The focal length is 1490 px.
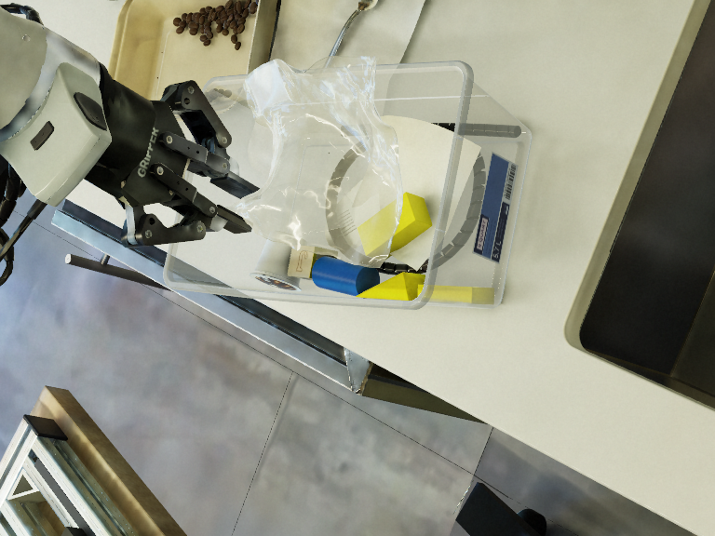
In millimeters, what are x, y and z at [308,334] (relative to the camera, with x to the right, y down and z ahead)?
(-47, 64, 1441)

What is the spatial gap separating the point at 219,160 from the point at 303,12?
15.14 inches

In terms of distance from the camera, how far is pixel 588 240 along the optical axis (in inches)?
46.07

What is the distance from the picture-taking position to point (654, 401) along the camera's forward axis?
1.09 meters

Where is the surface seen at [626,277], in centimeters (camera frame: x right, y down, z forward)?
(21.7, 0.8, 120.1)

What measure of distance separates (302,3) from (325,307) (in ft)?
1.03

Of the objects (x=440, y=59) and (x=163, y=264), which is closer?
(x=440, y=59)

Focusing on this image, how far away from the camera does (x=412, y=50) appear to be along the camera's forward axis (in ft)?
4.46

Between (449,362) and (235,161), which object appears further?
(449,362)

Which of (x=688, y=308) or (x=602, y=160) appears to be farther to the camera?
(x=688, y=308)

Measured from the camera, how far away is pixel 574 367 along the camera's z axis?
115.2 cm

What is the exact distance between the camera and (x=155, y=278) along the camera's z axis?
5.378ft

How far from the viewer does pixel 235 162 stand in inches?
44.79

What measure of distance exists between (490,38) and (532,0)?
5.0 centimetres

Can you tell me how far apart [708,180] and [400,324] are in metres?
0.29

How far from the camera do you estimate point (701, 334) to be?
1270 mm

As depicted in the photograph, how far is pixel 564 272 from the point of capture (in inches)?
46.45
